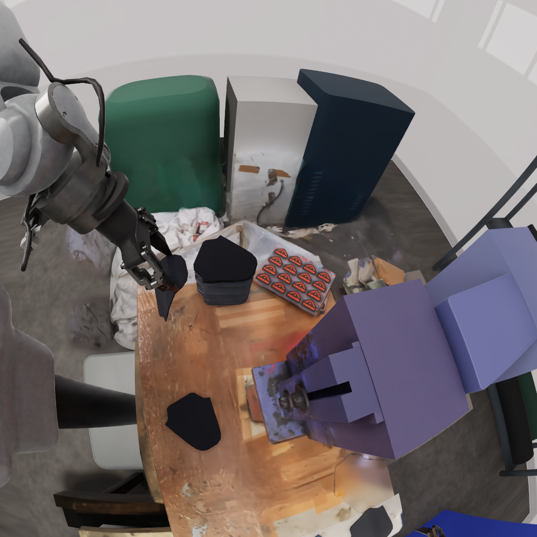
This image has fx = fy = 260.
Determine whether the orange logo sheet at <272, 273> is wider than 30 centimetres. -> no
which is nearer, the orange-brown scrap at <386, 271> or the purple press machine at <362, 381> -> the purple press machine
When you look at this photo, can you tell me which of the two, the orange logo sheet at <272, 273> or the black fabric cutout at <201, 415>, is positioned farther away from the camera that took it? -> the orange logo sheet
